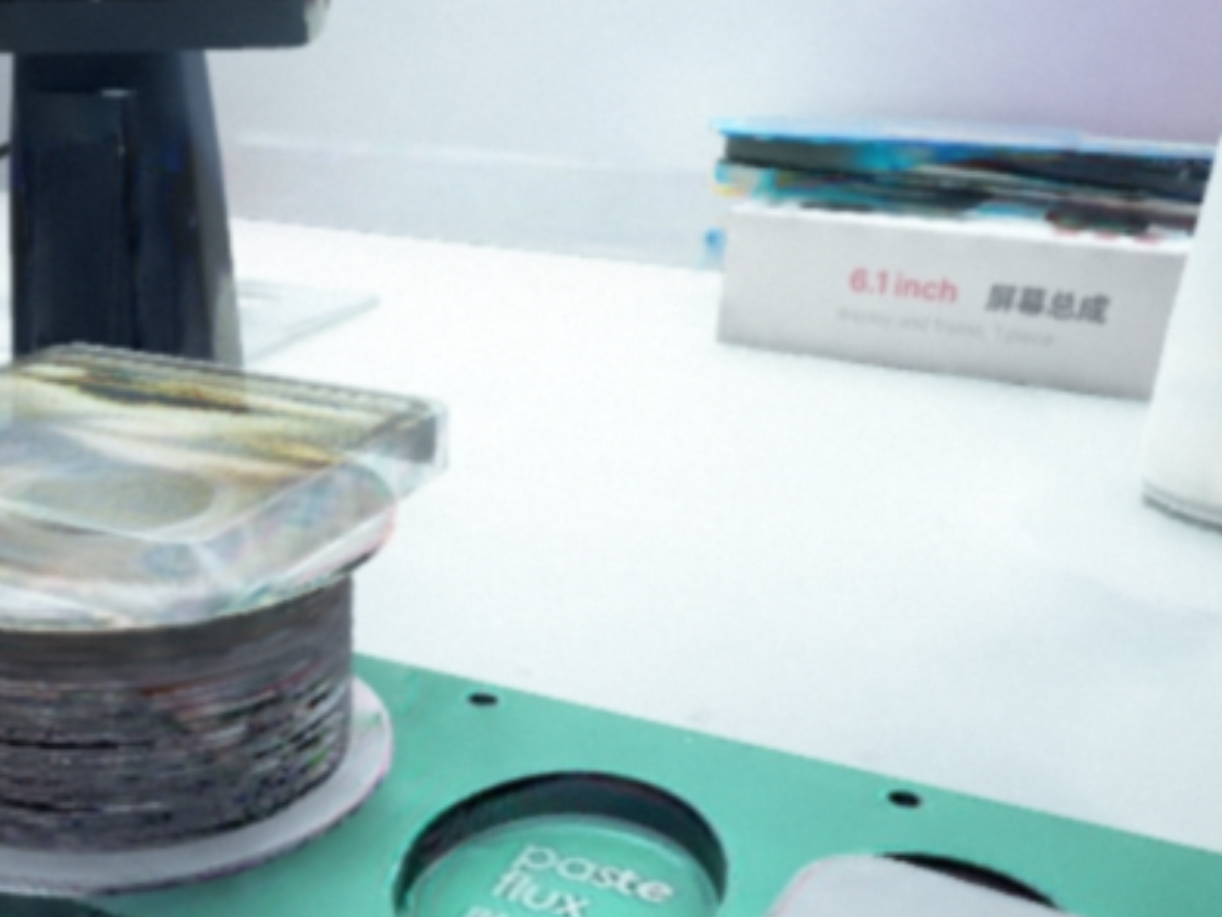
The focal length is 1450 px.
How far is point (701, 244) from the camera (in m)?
0.546
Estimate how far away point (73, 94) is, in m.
0.223
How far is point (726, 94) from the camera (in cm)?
52.2
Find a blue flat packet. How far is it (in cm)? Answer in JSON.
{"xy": [810, 132], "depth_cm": 41.9}
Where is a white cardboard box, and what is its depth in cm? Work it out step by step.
Location: (878, 284)
Opposite edges: (940, 372), (961, 217)
Apparent span = sqrt((961 - 940)^2 + (372 - 217)^2) = 156 px
True span: about 4.2 cm
Distance = focal length * true span / apparent span = 1450 * 4.2 / 156 = 39.0 cm
